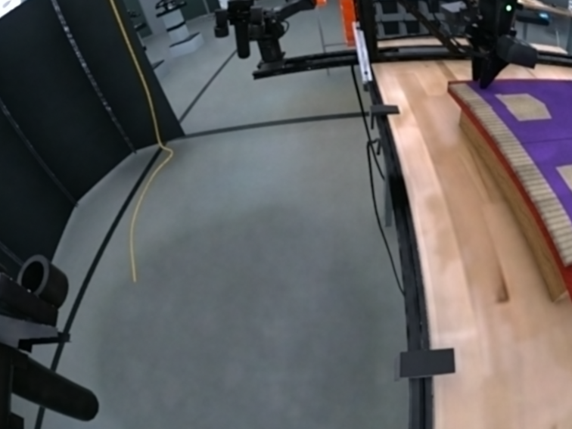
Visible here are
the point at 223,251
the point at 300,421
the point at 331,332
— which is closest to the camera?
the point at 300,421

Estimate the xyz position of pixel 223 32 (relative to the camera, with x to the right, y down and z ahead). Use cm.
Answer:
(-12.2, -34.1, 45.8)

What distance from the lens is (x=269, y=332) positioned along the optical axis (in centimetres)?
110.2

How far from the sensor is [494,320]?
21.9 cm

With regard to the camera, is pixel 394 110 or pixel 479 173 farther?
pixel 394 110

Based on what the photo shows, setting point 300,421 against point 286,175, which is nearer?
point 300,421

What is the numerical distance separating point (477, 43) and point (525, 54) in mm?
107

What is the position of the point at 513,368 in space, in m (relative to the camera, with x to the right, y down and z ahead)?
(0.210, 0.152, 0.183)

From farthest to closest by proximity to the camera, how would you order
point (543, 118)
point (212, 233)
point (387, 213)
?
point (212, 233) > point (387, 213) > point (543, 118)

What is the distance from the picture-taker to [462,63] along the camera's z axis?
0.54 m

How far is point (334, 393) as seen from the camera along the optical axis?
88.9cm

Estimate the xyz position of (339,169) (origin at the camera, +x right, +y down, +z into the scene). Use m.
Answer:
(0.304, -0.257, 1.597)

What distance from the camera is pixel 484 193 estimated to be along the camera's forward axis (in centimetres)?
31.2

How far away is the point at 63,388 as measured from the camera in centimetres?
13.6

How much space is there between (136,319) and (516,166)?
5.088 feet

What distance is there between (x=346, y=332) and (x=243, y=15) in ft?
3.50

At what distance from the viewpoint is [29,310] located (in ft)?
0.34

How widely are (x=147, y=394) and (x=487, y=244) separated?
1353 millimetres

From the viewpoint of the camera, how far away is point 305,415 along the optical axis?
85.8cm

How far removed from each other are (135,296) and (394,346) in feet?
4.17

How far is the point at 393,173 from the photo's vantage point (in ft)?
1.23

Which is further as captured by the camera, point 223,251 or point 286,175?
point 286,175

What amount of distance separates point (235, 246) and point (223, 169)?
2.096 ft
